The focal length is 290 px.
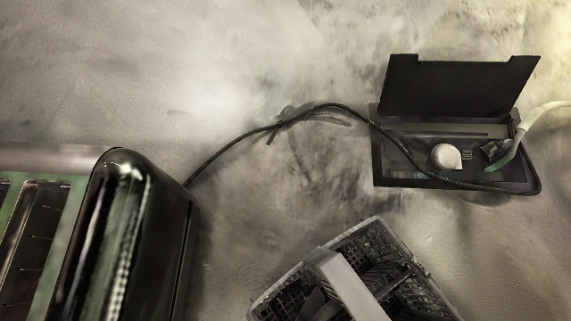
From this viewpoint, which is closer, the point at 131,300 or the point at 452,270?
the point at 131,300

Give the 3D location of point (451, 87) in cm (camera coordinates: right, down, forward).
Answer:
(23.8, -10.5, 42.0)

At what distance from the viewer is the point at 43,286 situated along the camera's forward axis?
197 mm

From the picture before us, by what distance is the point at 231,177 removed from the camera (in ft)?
1.374

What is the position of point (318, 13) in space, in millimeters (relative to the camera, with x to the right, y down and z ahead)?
(59, -265, 527)

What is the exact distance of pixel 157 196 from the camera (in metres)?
0.263

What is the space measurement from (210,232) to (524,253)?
0.409 meters

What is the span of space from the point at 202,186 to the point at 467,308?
37.1 cm

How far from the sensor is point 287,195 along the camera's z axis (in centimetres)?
40.8

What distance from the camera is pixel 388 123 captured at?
17.70 inches

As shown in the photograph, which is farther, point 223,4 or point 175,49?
point 223,4

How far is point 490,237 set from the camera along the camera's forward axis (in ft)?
1.258

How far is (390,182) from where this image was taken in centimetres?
41.0

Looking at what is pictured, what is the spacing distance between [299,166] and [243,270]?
0.160 metres

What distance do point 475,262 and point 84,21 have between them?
734 millimetres

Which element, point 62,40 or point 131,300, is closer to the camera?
point 131,300

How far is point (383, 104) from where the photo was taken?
441 mm
